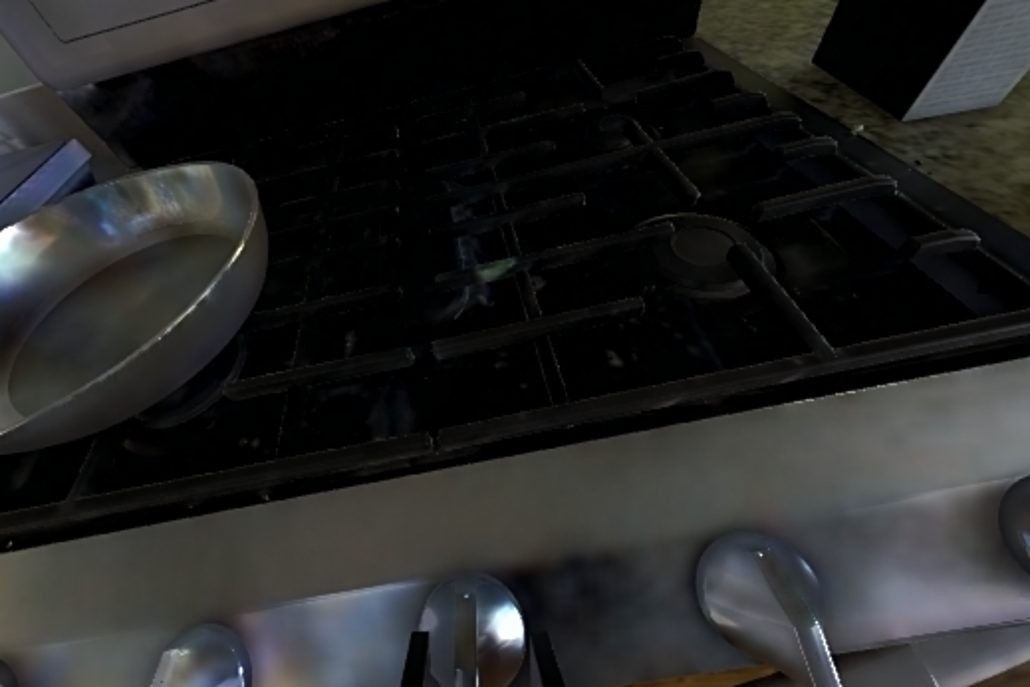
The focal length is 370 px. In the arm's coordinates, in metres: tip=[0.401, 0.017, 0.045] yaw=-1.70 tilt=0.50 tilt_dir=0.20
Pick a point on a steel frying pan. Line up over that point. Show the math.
Steel frying pan: at (2, 350)
Going straight down, the gripper lands at: (488, 651)
Error right in the picture ≈ -0.375 m
Error up in the picture ≈ 0.182 m
Picture right, in the arm's axes = (cos(yaw), sin(yaw)) = (cos(-1.70), sin(-1.70)) = (-0.129, -0.992)
Picture up, in the arm's axes = (-sin(yaw), cos(yaw)) = (0.992, -0.129)
Move = error right × picture right + error up × picture up = -0.375 × (-0.129, -0.992) + 0.182 × (0.992, -0.129) = (0.229, 0.349) m
Target = tip + move = (0.401, 0.017) + (0.229, 0.349) = (0.630, 0.366) m
Distance to move = √(0.229² + 0.349²) = 0.417 m
Lined up already (within 0.02 m)? 0.417 ≥ 0.02, so no
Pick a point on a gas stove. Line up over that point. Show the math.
Gas stove: at (1017, 290)
Going straight down, the gripper lands at: (488, 651)
Error right in the picture ≈ 0.302 m
Error up in the picture ≈ 0.158 m
Picture right, in the arm's axes = (cos(yaw), sin(yaw)) = (cos(-1.70), sin(-1.70)) = (-0.129, -0.992)
Picture up, in the arm's axes = (-sin(yaw), cos(yaw)) = (0.992, -0.129)
Move = error right × picture right + error up × picture up = 0.302 × (-0.129, -0.992) + 0.158 × (0.992, -0.129) = (0.118, -0.320) m
Target = tip + move = (0.401, 0.017) + (0.118, -0.320) = (0.519, -0.303) m
Distance to move = √(0.118² + (-0.320)²) = 0.341 m
Lined up already (within 0.02 m)? 0.341 ≥ 0.02, so no
